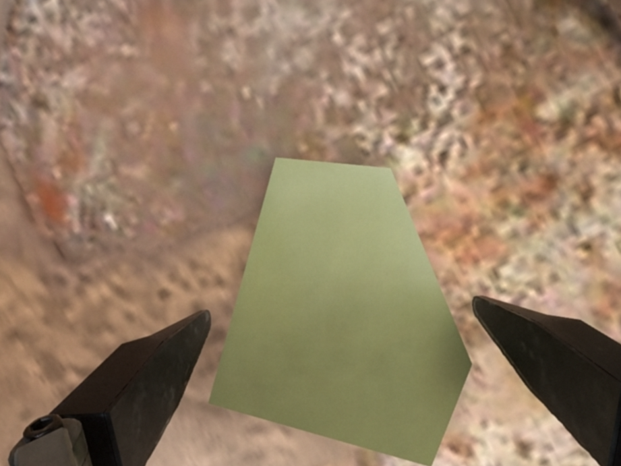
Prompt: Is it the case that pixel (356, 286) is closer to the camera than pixel (535, 348)?
Response: Nope

Prompt: Which lies at a shorter distance from the camera: the pale green slab seen at (357, 320) or pixel (596, 415)? Tell me briefly.
Response: Pixel (596, 415), by the look of it.

Prompt: Depth estimate for pixel (355, 181), please. Measure in metres. Answer in a sentence.
Response: That's 0.123 meters.

Prompt: Pixel (124, 400) and pixel (324, 199): which one is nearer to the camera? Tell me briefly.
Response: Going with pixel (124, 400).

Prompt: Straight-line distance, the pale green slab seen at (357, 320) to pixel (124, 400) in metres? Answer in a sentence.
Response: It comes to 0.081 meters.

Prompt: Find the distance between pixel (355, 181) and pixel (324, 199). Measure in metres. Tell me briefly.
Response: Roughly 0.013 meters.

Prompt: Could you estimate how far pixel (306, 253) is from the camera in metres? Answer in a sentence.
Response: I'd estimate 0.125 meters.

